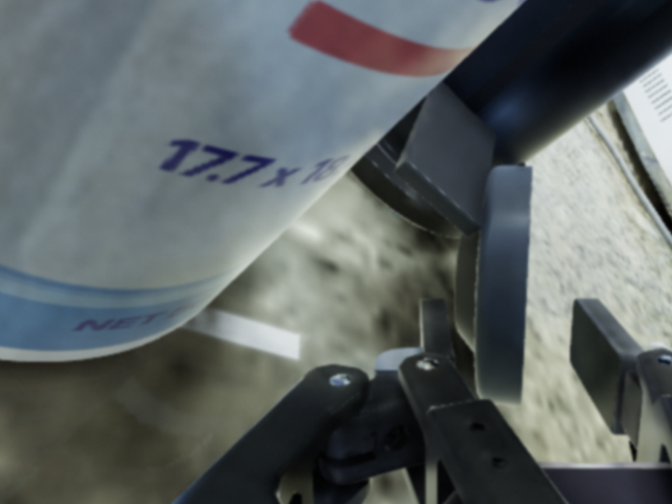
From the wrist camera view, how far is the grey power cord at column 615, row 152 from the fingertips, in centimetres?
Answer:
44.0 cm
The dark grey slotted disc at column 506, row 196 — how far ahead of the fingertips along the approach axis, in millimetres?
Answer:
27 mm
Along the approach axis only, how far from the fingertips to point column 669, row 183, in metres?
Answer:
0.382 m
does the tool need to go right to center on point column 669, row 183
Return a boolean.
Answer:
true
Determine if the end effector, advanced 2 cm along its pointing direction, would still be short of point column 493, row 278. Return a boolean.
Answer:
false
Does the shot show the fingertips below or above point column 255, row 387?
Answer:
above
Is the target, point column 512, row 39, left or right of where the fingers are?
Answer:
right
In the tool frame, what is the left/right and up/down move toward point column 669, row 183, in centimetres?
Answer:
right 23.1 cm, down 3.0 cm
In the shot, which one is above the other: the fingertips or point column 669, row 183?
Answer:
point column 669, row 183
